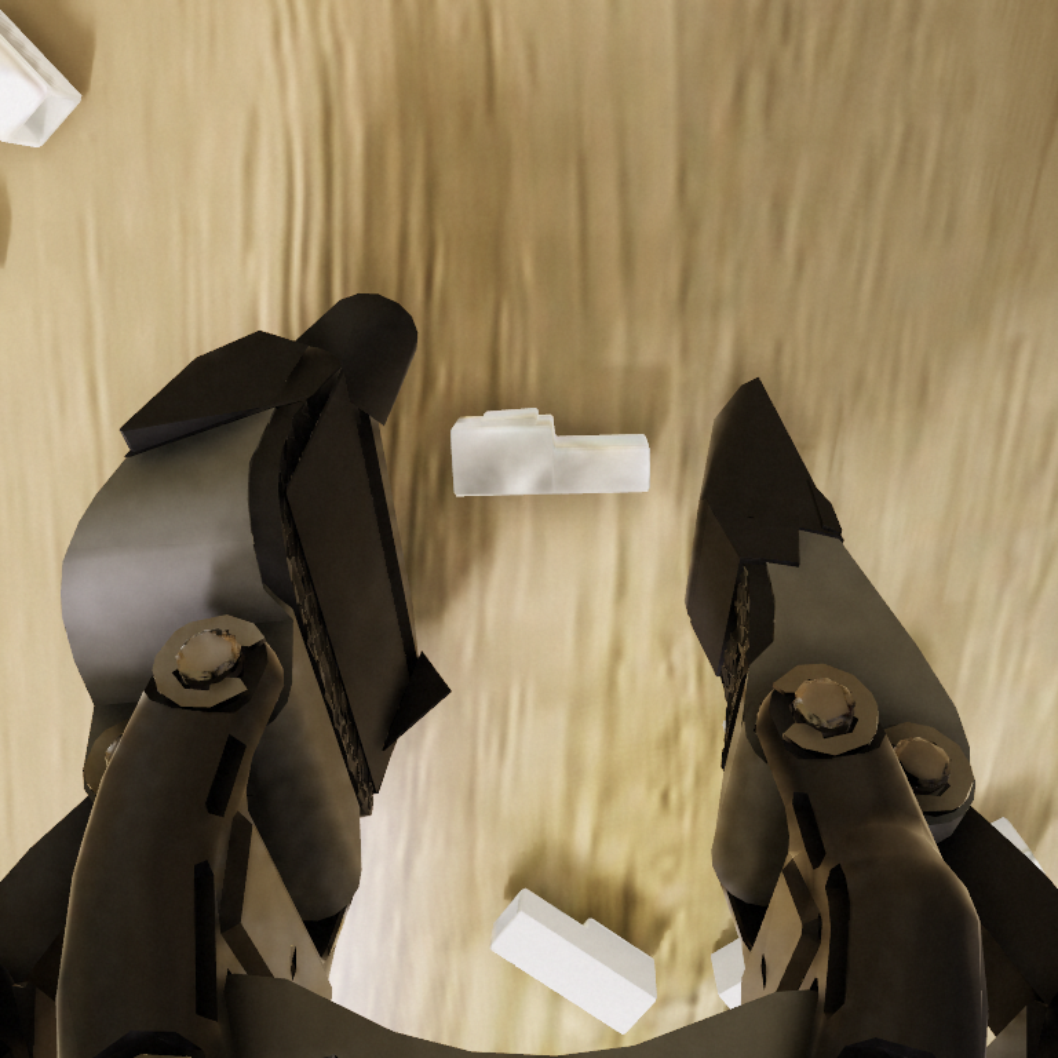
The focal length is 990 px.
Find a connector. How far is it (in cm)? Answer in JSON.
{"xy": [555, 463], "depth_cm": 12.8}
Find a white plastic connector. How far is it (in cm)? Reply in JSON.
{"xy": [620, 973], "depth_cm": 15.0}
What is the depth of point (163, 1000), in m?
0.060
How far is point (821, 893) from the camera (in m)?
0.070
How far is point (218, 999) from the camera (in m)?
0.064
